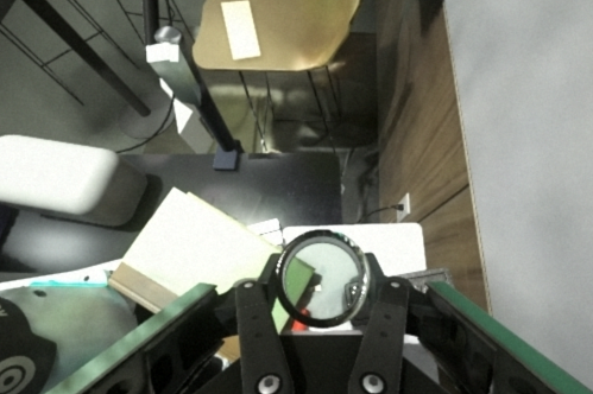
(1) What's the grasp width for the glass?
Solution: 5.3 centimetres
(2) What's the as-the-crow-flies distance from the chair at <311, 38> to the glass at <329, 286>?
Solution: 89.7 centimetres
